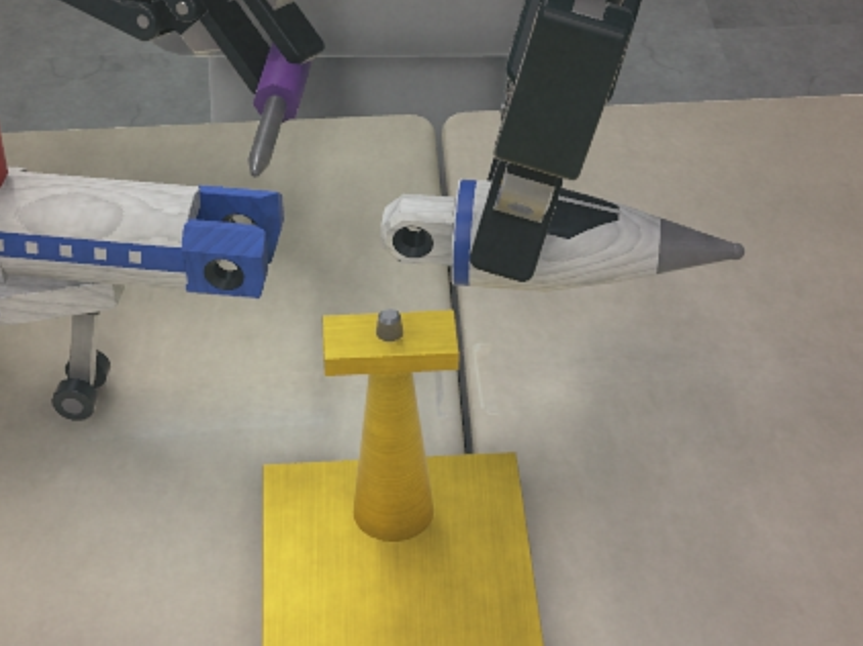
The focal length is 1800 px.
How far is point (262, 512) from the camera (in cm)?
61.8
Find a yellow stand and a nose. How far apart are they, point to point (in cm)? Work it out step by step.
Yellow stand: pixel (391, 532), depth ≈ 60.5 cm
Nose: pixel (626, 234), depth ≈ 59.2 cm
Gap across the image ≈ 12.7 cm
Depth gap = 60.5 - 59.2 = 1.3 cm
Straight-line distance = √(gap across the image² + depth gap²) = √(12.7² + 1.3²) = 12.8 cm
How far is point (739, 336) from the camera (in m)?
0.70
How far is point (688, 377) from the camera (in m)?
0.68
